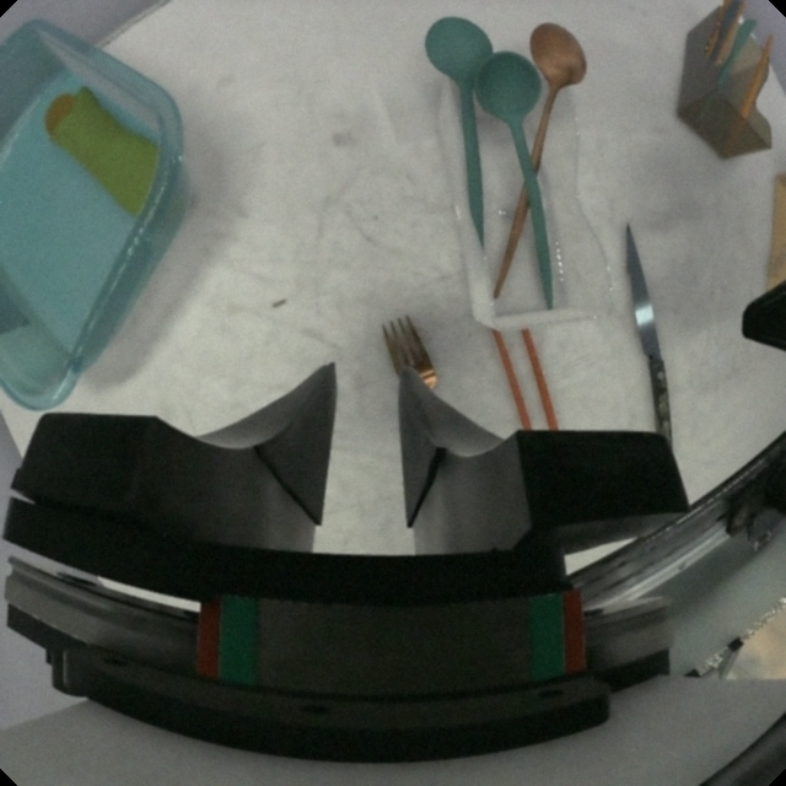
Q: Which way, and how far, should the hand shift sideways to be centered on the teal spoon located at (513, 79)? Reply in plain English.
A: Something like 8.1 cm right.
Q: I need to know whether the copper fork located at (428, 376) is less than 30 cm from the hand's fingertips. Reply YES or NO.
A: YES
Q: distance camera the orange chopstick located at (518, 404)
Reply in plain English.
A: Maybe 27.1 cm.
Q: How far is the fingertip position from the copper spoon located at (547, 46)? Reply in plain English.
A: Distance is 22.0 cm.
